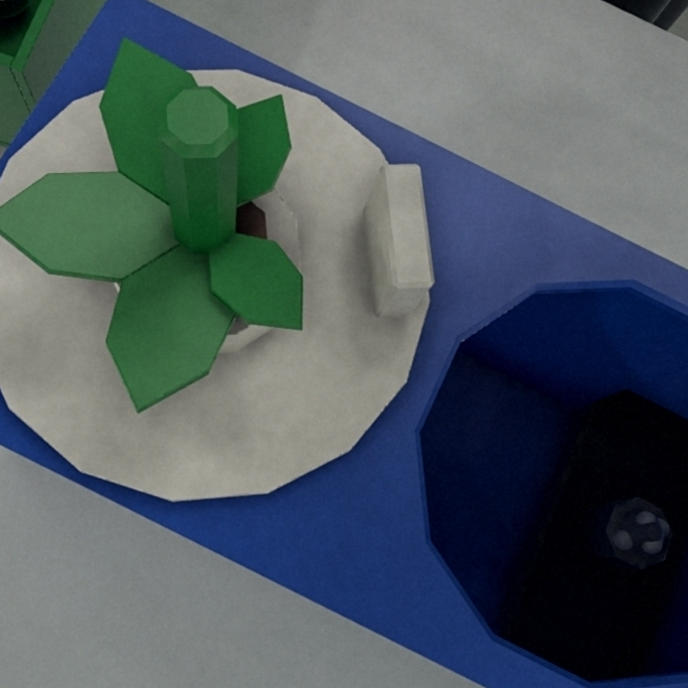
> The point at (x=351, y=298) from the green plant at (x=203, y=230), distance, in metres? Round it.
0.05m.
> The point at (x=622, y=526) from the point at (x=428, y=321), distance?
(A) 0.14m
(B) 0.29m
(A)
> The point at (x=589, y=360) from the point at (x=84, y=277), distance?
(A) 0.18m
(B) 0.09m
(A)
